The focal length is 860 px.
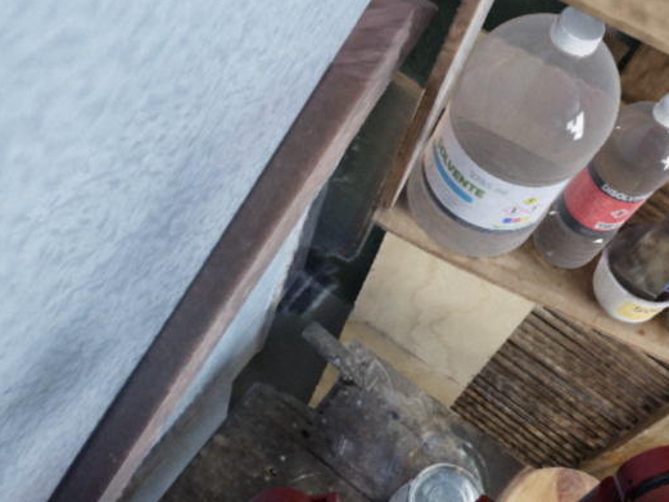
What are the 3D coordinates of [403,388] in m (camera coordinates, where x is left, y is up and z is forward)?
(-0.104, -0.205, 1.286)

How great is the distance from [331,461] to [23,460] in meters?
0.538

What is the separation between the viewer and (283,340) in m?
2.112

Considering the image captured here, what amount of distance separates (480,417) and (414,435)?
538 millimetres

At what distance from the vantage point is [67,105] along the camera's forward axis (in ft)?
1.481

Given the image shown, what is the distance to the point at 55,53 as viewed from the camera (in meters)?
0.413

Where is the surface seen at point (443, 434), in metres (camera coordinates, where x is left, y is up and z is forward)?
(-0.161, -0.270, 1.264)

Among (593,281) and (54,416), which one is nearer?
(54,416)

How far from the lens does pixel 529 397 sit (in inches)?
63.20

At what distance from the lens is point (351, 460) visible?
123.0 cm

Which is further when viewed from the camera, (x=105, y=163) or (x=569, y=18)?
(x=569, y=18)

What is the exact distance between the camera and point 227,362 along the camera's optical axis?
1.316 m

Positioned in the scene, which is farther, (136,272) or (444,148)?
(444,148)

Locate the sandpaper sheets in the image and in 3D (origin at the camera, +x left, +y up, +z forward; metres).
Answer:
[638,277], at (-0.329, -0.029, 0.922)

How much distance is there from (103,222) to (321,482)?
728 mm

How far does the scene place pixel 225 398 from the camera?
59.35 inches

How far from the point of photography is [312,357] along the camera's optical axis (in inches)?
82.84

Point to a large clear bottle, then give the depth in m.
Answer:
(488, 203), 0.865 m

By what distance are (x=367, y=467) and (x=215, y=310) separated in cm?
48.2
